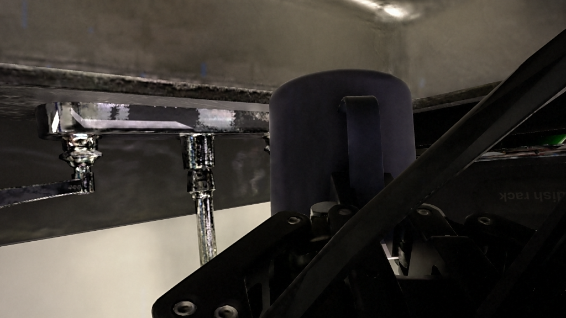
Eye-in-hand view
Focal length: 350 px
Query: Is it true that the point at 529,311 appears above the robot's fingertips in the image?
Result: No.
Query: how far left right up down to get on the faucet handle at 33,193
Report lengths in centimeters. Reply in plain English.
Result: Needs 20.6cm to the left and 3.1cm down to point at the faucet handle at 33,193.
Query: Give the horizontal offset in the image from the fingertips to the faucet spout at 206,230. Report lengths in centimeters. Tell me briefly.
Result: I'd say 11.0cm to the left.
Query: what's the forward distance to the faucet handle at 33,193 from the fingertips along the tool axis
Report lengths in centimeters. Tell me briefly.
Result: The faucet handle at 33,193: 5.9cm.
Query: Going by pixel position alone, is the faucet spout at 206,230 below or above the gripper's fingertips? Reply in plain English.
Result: The faucet spout at 206,230 appears below the gripper's fingertips in the photo.
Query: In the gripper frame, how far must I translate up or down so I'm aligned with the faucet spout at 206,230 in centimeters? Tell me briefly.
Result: 10.4cm down in the wrist view.
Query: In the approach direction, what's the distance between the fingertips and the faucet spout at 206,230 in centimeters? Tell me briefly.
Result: 13.2cm from the fingertips.
